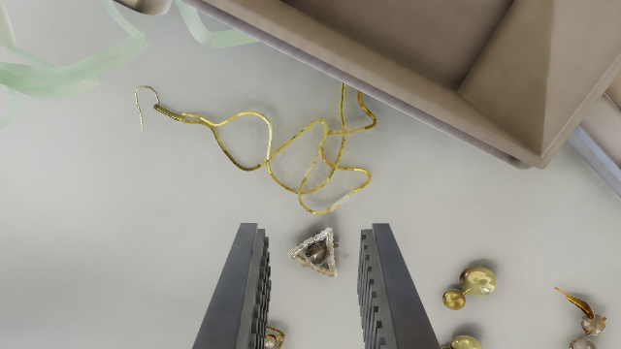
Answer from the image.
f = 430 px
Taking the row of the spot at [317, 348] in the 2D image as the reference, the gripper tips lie above it.
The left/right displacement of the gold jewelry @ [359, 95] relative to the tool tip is 0.016 m to the right.
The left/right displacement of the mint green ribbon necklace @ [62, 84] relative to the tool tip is 0.085 m to the left.
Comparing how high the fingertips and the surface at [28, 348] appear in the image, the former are higher.
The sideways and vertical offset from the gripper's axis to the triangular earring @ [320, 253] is 0.003 m to the right and 0.032 m down.
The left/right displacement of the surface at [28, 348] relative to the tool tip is 0.137 m to the left.
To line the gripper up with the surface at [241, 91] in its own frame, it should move 0.026 m to the left and 0.030 m up.
